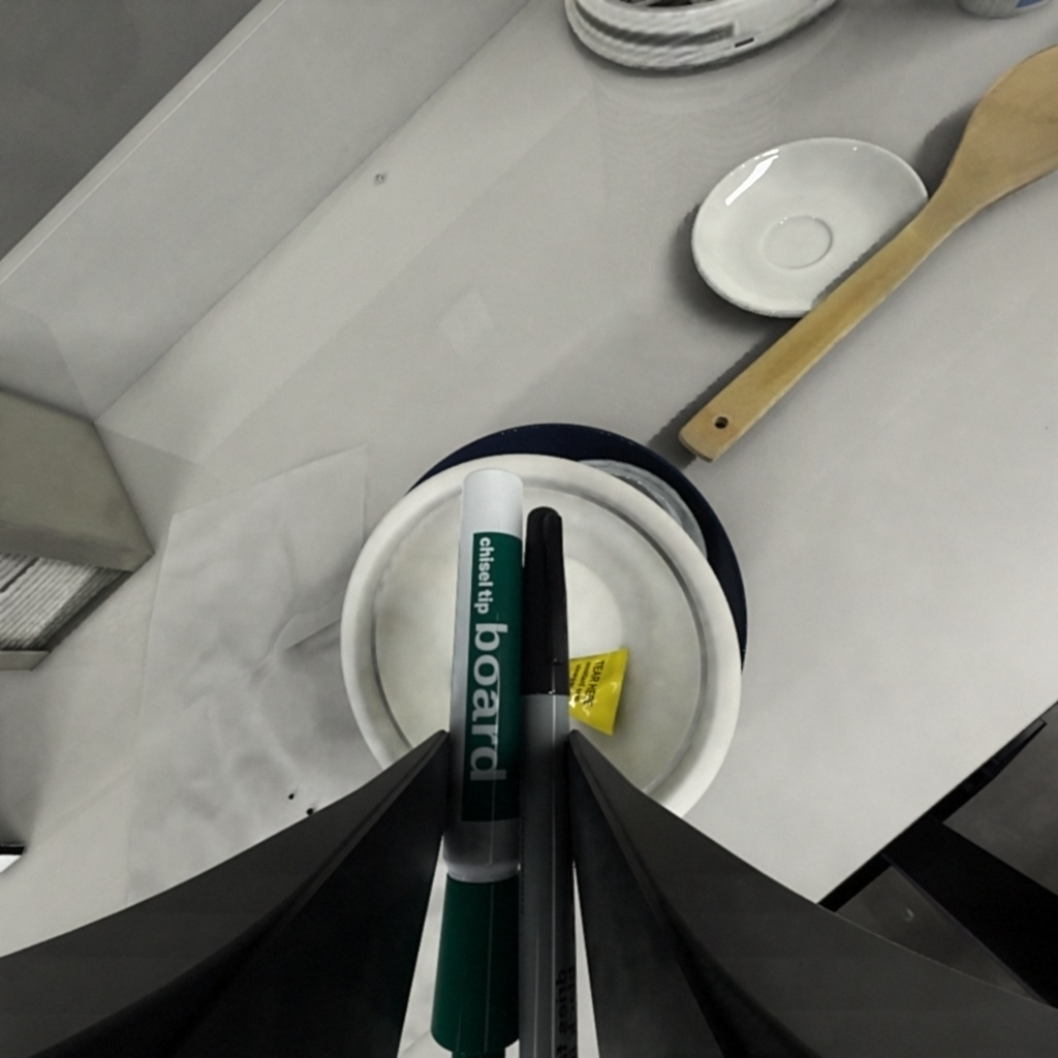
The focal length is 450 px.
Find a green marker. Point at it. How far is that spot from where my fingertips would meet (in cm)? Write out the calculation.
Where the fingertips would meet: pixel (505, 744), depth ≈ 10.5 cm
Green marker: pixel (495, 658), depth ≈ 10.3 cm
Ahead = object depth - fingertip depth = 10.3 - 10.5 = -0.2 cm
Right of the fingertips ≈ -0.2 cm
Down from the fingertips ≈ -2.0 cm
Total distance = √(ahead² + right² + down²) = √((-0.2)² + (-0.2)² + (-2.0)²) = 2.0 cm
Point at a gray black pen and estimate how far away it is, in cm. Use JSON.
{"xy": [553, 1028], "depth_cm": 7.7}
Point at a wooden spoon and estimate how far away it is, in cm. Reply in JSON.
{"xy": [1016, 117], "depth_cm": 23.6}
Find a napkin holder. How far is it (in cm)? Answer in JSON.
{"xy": [70, 523], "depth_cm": 31.3}
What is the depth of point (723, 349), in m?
0.275
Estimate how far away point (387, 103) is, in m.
0.382
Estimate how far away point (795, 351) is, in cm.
23.8
